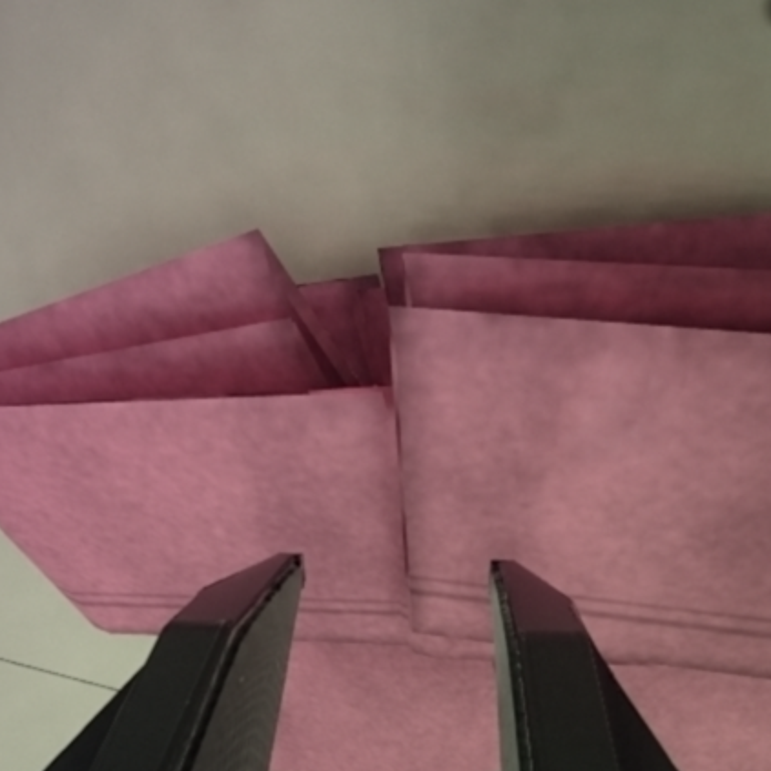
[INFO] fingertips to the spot at pixel (760, 112): 3.7 inches
